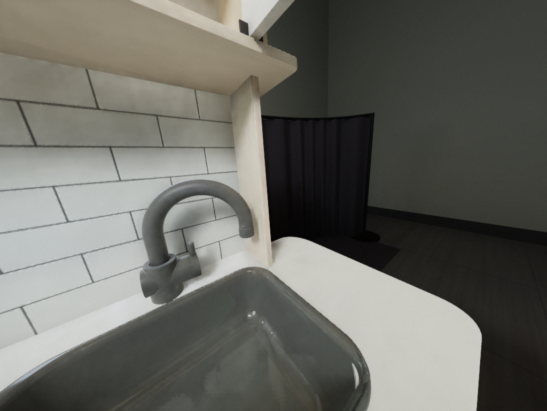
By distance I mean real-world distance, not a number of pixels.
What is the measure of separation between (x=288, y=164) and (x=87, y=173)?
3.849 feet

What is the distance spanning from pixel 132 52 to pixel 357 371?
0.318 meters

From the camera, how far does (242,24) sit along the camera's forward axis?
0.141m

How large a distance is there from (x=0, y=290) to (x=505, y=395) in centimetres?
110.2

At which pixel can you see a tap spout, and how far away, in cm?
(236,202), 20.1 cm

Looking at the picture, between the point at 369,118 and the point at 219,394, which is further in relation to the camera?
the point at 369,118

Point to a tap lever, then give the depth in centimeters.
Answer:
[193,256], 21.3 centimeters

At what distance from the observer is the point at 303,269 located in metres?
0.233

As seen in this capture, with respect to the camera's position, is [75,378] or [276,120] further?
[276,120]

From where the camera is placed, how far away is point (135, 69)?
161mm

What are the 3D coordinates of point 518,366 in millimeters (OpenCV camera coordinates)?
(815, 536, 526)

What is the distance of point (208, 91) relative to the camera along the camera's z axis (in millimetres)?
217

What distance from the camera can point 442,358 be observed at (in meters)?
0.121

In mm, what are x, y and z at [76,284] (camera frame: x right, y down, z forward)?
(-219, 88, 176)

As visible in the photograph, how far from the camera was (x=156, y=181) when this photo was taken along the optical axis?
20.3cm

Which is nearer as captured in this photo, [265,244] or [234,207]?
[234,207]

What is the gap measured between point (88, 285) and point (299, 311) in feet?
0.792

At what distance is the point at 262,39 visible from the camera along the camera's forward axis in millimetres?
154

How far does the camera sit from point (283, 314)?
187mm
